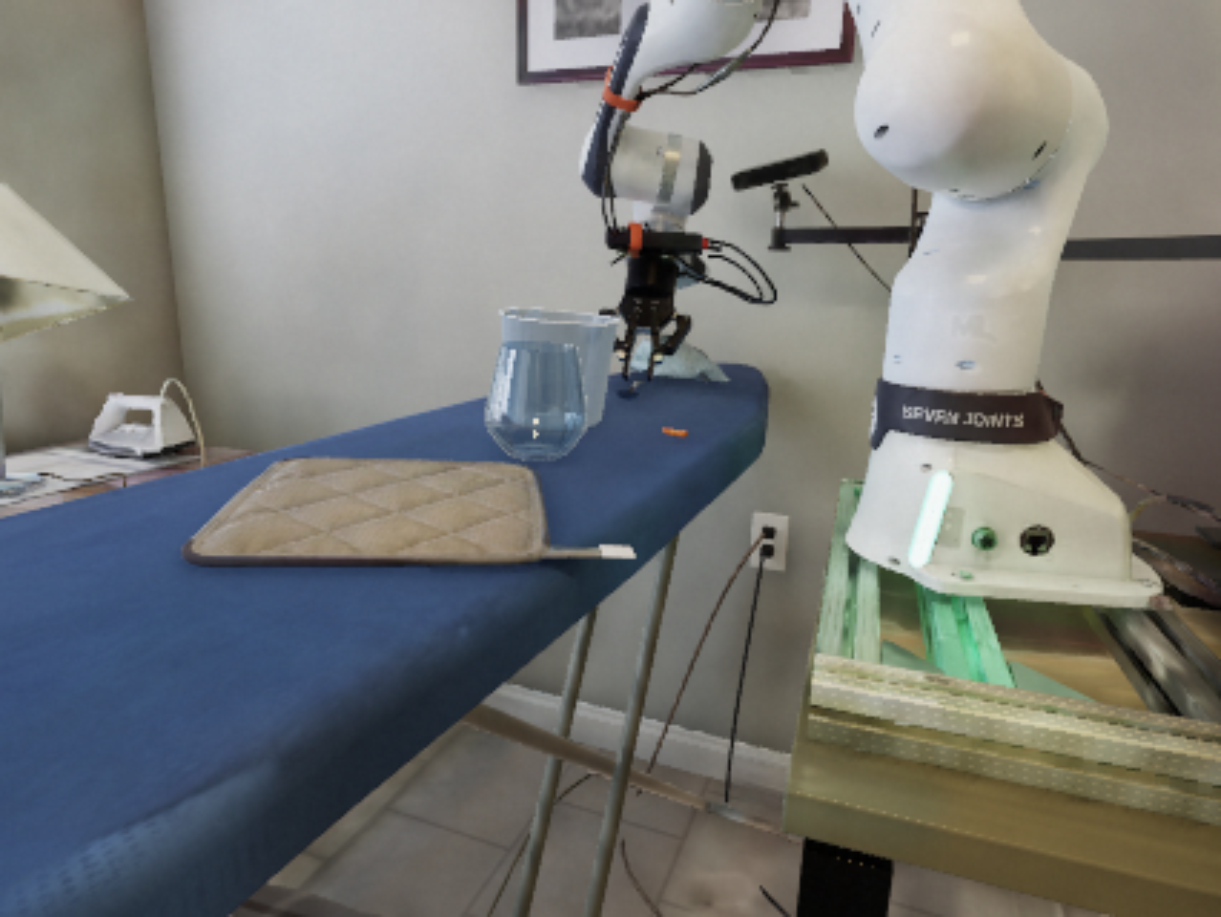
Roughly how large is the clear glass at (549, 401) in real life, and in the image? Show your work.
Real span ≈ 8.8 cm
Edge pixels: (487, 401), (587, 401)
Span in pixels = 587 − 487 = 100 px
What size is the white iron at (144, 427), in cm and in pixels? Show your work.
Real span ≈ 21.3 cm
Edge pixels: (94, 424), (192, 431)
Span in pixels = √((192 − 94)² + (431 − 424)²) = 98 px
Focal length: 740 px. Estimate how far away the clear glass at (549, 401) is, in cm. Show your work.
Depth = focal length × real span / span in pixels = 740 × 8.8 / 100 = 65.1 cm
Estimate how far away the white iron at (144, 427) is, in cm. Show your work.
Depth = focal length × real span / span in pixels = 740 × 21.3 / 98 = 160.8 cm
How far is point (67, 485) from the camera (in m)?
1.365
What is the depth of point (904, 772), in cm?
40.6
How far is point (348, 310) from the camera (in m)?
1.754
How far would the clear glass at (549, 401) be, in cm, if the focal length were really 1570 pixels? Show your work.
Depth = focal length × real span / span in pixels = 1570 × 8.8 / 100 = 138.2 cm
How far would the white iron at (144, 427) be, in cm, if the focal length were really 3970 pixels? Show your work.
Depth = focal length × real span / span in pixels = 3970 × 21.3 / 98 = 862.9 cm
